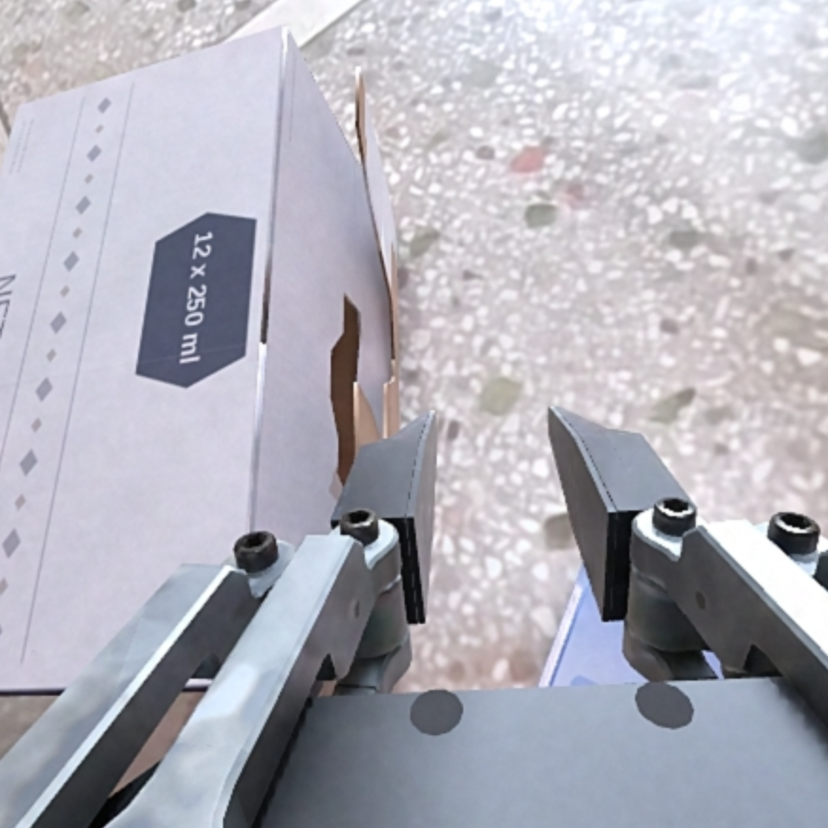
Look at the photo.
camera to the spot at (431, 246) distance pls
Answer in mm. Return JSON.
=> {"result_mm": 386}
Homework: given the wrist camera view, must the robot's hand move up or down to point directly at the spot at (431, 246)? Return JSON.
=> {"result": "up"}
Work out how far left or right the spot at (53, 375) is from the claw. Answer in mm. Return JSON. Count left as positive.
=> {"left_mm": 170}
